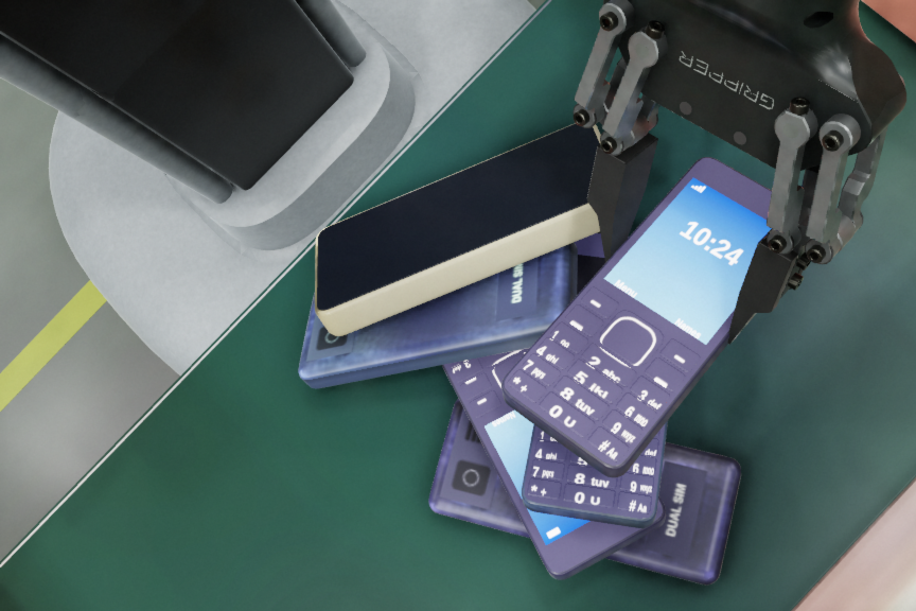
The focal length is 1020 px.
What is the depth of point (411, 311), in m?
0.46
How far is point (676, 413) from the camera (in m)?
0.46
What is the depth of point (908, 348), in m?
0.45
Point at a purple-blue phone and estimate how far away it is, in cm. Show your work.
Position in the image: (691, 289)
Edges: (601, 267), (716, 359)
Size in pixels = √((716 − 601)² + (359 − 267)²) = 147 px
Real size ≈ 5.6 cm
Depth = focal length × real size ÷ size in pixels = 1020 × 5.6 ÷ 147 = 38.9 cm
